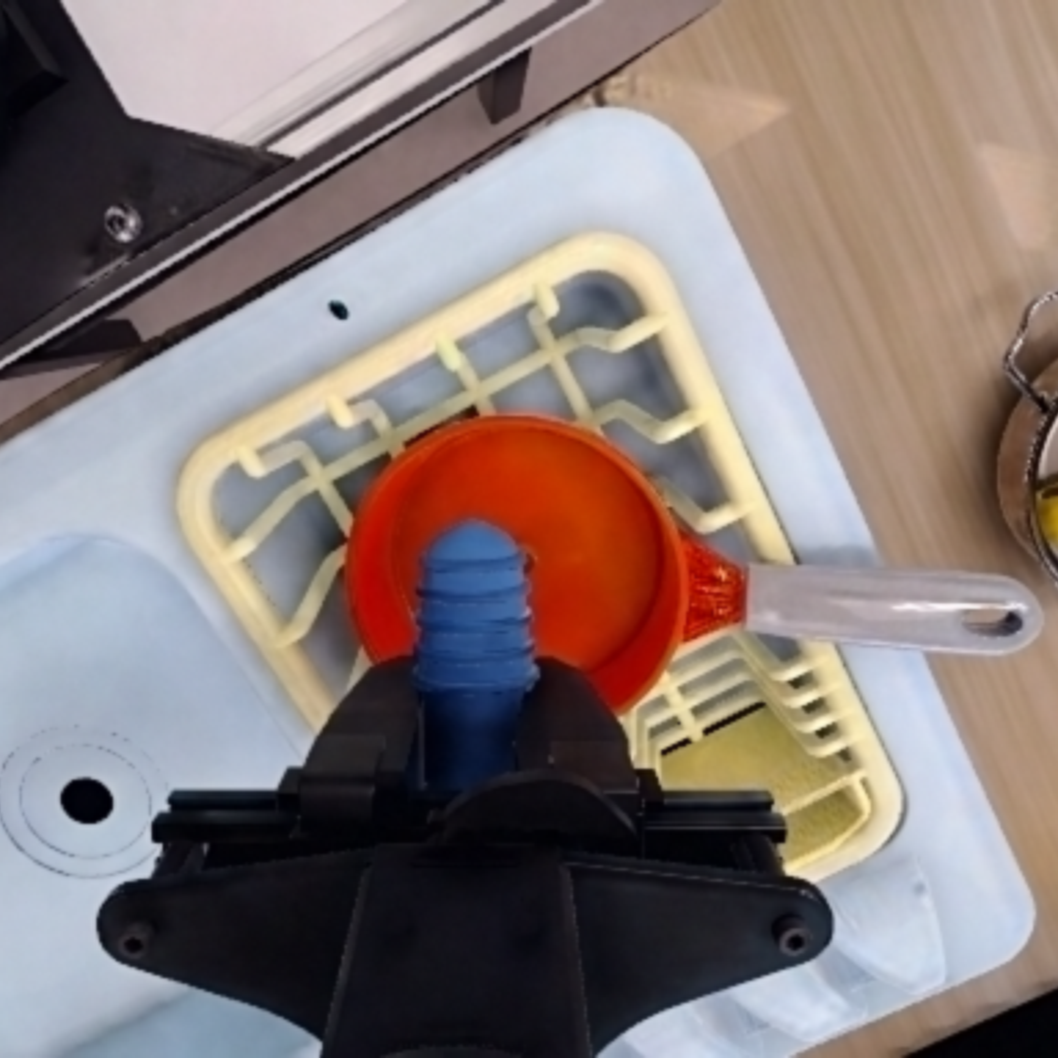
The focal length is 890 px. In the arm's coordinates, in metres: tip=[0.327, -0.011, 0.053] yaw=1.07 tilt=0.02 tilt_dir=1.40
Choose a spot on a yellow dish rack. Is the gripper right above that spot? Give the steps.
Yellow dish rack: pixel (681, 348)
Spot straight below the gripper: (479, 593)
Error right in the image ≈ 0.049 m
Error up in the image ≈ 0.073 m
Image right, in the arm's axes = (cos(yaw), sin(yaw)) = (cos(1.07), sin(1.07)) = (0.480, 0.877)
Image up, in the arm's axes = (-sin(yaw), cos(yaw)) = (-0.877, 0.480)
Move = error right × image right + error up × image up = 0.049 × (0.480, 0.877) + 0.073 × (-0.877, 0.480) = (-0.041, 0.078) m
Target = tip + move = (0.327, -0.011) + (-0.041, 0.078) = (0.286, 0.067) m
Distance to move = √((-0.041)² + 0.078²) = 0.088 m
Lined up (within 0.02 m)? 0.088 ≥ 0.02, so no
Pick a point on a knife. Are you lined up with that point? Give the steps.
Knife: pixel (1056, 505)
Spot straight below the gripper: (479, 593)
Error right in the image ≈ 0.190 m
Error up in the image ≈ 0.020 m
Image right, in the arm's axes = (cos(yaw), sin(yaw)) = (cos(1.07), sin(1.07)) = (0.480, 0.877)
Image up, in the arm's axes = (-sin(yaw), cos(yaw)) = (-0.877, 0.480)
Move = error right × image right + error up × image up = 0.190 × (0.480, 0.877) + 0.020 × (-0.877, 0.480) = (0.074, 0.176) m
Target = tip + move = (0.327, -0.011) + (0.074, 0.176) = (0.401, 0.165) m
Distance to move = √(0.074² + 0.176²) = 0.191 m
Lined up (within 0.02 m)? 0.191 ≥ 0.02, so no
